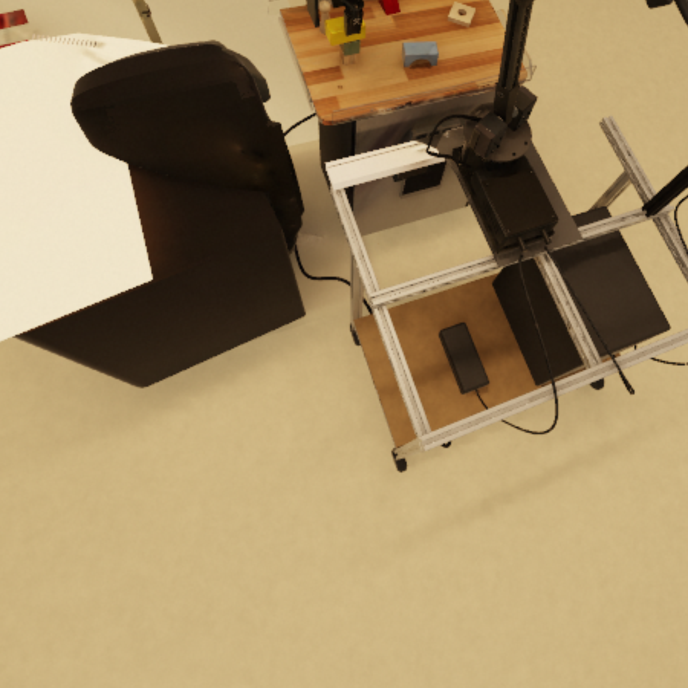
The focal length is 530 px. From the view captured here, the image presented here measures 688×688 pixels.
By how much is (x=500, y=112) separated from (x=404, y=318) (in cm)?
56.2

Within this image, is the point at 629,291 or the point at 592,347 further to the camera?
the point at 629,291

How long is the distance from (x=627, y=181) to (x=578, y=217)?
115 millimetres

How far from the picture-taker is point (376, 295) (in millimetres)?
766

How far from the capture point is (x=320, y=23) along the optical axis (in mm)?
874

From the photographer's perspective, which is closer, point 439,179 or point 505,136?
point 505,136

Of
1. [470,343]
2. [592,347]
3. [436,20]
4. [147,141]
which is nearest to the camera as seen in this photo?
[592,347]

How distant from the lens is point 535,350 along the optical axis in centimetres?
104.0

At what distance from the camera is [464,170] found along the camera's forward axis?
773 millimetres

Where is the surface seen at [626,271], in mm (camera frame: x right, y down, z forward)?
(491, -120, 848)

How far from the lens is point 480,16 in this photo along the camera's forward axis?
0.898 metres

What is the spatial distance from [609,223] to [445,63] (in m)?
0.411

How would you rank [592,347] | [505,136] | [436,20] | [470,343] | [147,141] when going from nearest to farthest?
[505,136], [592,347], [147,141], [436,20], [470,343]

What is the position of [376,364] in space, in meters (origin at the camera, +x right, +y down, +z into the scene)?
(0.072, 0.042, 1.128)

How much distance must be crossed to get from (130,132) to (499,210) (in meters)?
0.567

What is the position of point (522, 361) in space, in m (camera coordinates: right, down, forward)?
(0.387, 0.042, 1.122)

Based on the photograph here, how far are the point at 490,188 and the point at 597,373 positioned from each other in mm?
314

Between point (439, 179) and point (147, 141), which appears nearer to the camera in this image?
point (147, 141)

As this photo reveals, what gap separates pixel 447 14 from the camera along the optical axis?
0.899 metres

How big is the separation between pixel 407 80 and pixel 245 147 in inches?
12.18

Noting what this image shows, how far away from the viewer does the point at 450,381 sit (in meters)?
1.116

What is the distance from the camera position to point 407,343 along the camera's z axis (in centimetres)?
113.6

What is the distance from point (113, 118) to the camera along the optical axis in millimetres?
822
